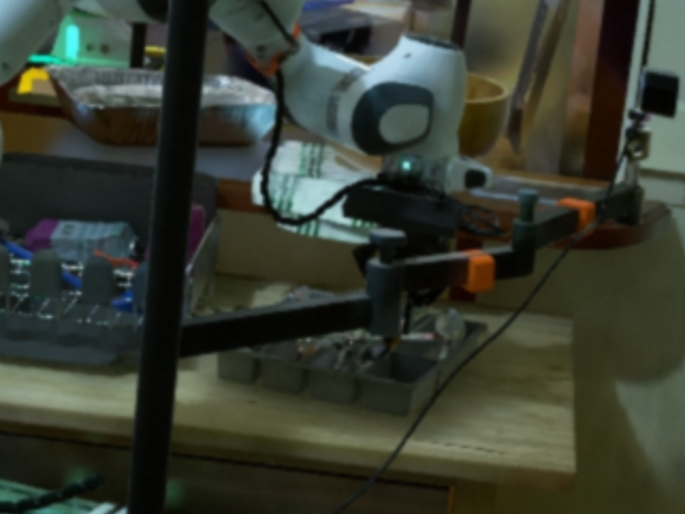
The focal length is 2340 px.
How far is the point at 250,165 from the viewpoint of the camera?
125.08 inches

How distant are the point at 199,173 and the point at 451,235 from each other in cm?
54.1

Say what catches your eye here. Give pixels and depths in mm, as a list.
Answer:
- foil tray (120,120): 3165 mm

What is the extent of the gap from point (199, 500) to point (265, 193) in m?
0.36

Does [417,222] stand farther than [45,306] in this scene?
No

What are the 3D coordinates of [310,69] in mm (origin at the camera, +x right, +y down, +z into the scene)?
(-36, -214, 2658)

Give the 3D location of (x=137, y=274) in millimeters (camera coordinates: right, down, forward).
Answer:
(-238, 20, 2715)

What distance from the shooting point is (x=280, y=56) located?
260.9 centimetres

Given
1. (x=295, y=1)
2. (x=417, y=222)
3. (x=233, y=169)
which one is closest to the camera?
(x=295, y=1)

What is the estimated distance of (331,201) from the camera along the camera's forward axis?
2682 millimetres

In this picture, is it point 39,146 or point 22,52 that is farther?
point 39,146

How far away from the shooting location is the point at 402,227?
104.11 inches

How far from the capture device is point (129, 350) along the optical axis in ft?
9.15

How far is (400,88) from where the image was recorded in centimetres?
260.4

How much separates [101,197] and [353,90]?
0.55 metres

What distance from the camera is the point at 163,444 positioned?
1843mm

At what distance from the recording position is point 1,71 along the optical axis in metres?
2.22
